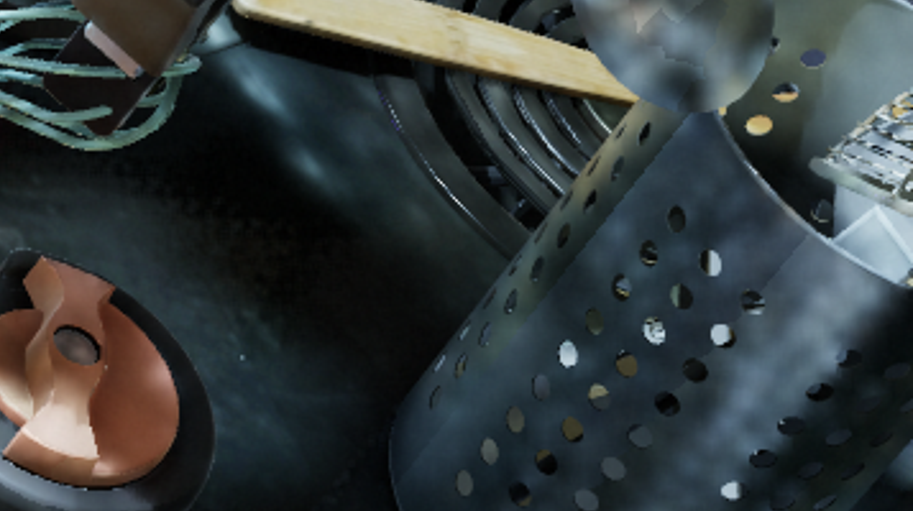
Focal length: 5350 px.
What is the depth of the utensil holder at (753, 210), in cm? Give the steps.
True size ~ 11.8 cm
Edge pixels: (556, 204), (889, 465)
Size in the image = sqrt((889 - 556)**2 + (465 - 204)**2) = 423 px
Depth = focal length * true size / size in the image = 5350 * 11.8 / 423 = 149.2 cm
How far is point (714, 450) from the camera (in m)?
1.47
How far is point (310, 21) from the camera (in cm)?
165.6
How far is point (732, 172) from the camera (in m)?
1.43
